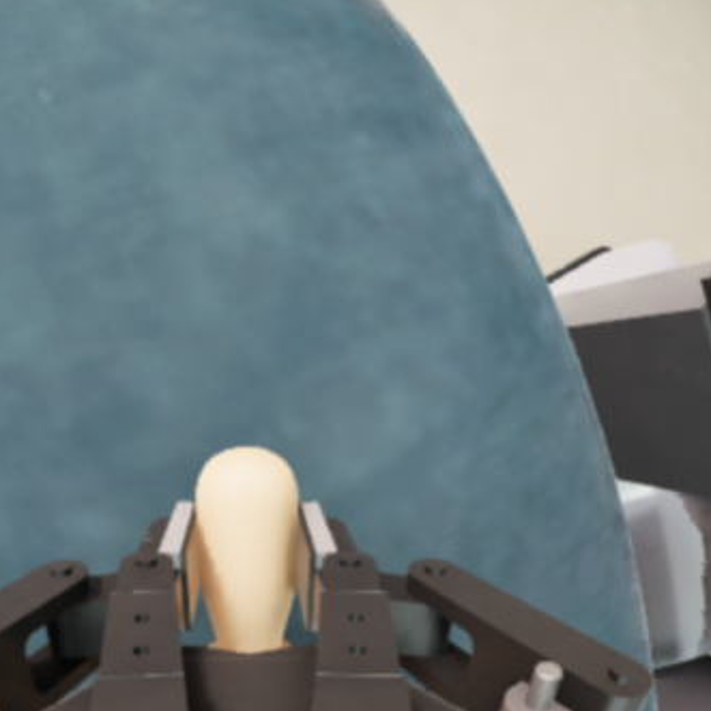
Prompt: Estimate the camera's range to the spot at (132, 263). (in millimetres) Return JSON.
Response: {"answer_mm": 179}

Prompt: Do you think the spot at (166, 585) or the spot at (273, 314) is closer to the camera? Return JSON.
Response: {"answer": "spot at (166, 585)"}

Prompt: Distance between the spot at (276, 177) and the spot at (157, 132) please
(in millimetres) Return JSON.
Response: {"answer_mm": 51}

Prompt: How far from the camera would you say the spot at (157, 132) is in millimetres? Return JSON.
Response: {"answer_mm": 185}

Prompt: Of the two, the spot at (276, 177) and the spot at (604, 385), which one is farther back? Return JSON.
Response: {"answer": "spot at (604, 385)"}

